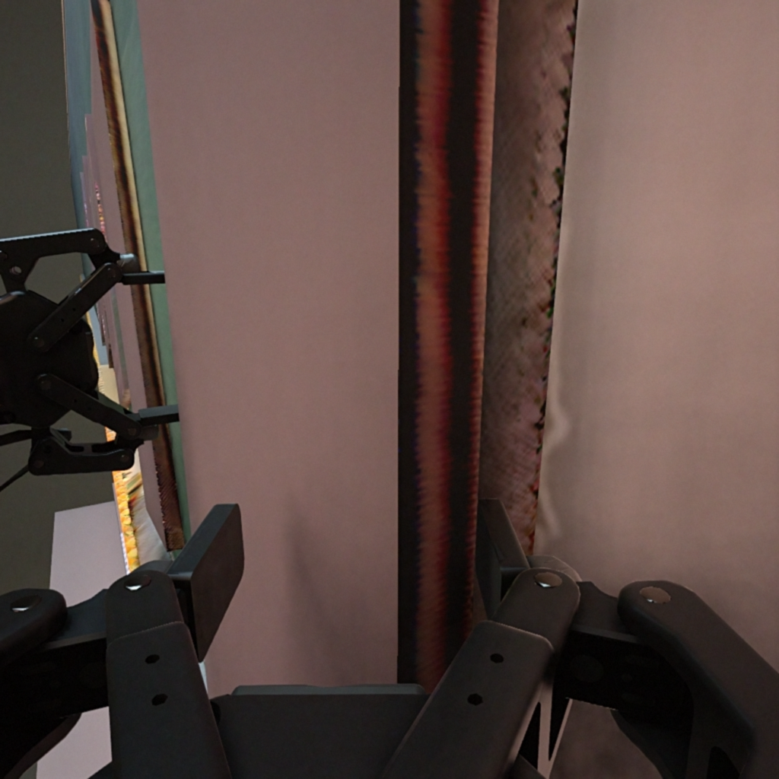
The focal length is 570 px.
1. how far is the spot at pixel (528, 187) off the gripper centerline, left or right?
[A] 5 cm to the left [B] 5 cm to the right
B
2. In the end effector's frame, what's the up/down move from the current aim to the spot at pixel (528, 187)?
[A] 9 cm down [B] 9 cm up
B
3. Is the spot at pixel (570, 46) left or right of the robot hand?
[A] right [B] left
A
4. How far must the end effector move forward until its tips are level with the spot at pixel (570, 46) in cm? Roughly is fine.
2 cm
5. In this image, is the spot at pixel (79, 352) less than 60 cm from the tips of the fingers?
[A] No [B] Yes
B
